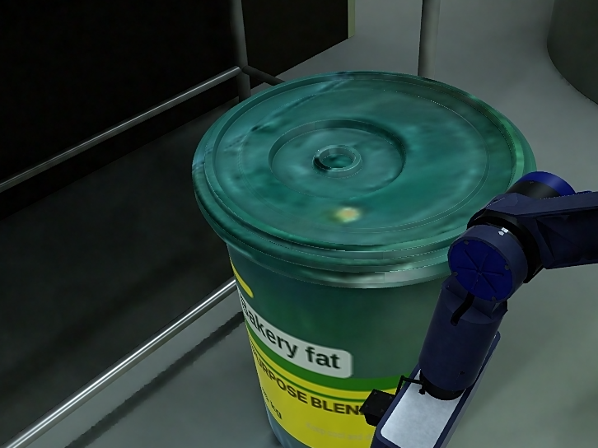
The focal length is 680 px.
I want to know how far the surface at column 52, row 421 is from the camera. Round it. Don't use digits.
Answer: one hundred nine centimetres
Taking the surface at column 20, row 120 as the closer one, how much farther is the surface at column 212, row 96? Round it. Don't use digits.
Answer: forty-one centimetres
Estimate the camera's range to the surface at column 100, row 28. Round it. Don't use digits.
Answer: one hundred sixty-six centimetres
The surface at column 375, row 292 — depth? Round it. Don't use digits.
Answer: eighty centimetres
